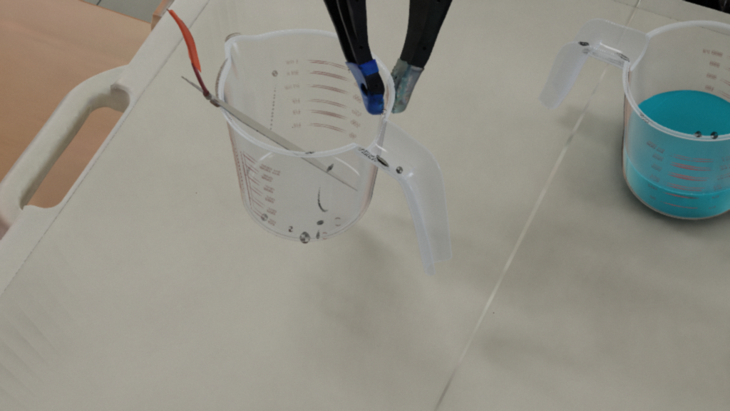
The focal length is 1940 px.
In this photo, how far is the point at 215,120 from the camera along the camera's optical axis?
1.167m

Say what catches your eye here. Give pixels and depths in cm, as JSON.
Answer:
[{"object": "metal plate", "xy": [251, 124], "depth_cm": 98.0}, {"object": "beaker", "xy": [656, 115], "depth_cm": 113.2}]

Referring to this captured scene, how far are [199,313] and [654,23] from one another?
0.359 m

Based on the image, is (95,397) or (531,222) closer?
(95,397)

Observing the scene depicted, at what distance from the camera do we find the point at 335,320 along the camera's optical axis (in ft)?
3.520

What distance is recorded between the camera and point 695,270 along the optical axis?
3.606ft

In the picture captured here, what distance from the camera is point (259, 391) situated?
104.2cm

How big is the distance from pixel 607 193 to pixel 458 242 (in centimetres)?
9.6

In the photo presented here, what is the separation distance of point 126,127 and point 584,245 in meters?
0.283

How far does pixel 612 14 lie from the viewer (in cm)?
123.0

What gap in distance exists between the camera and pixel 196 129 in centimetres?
116.2

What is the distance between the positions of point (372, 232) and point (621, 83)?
0.639 feet

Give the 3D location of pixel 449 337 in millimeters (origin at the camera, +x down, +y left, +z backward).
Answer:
(72, -47, -1067)

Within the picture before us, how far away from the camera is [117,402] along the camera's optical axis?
40.80 inches

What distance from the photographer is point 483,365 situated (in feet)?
3.461

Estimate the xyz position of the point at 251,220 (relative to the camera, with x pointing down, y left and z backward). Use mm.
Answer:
(9, 66, -1118)

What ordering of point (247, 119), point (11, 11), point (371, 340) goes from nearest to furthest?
point (247, 119), point (371, 340), point (11, 11)

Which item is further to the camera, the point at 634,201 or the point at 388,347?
the point at 634,201
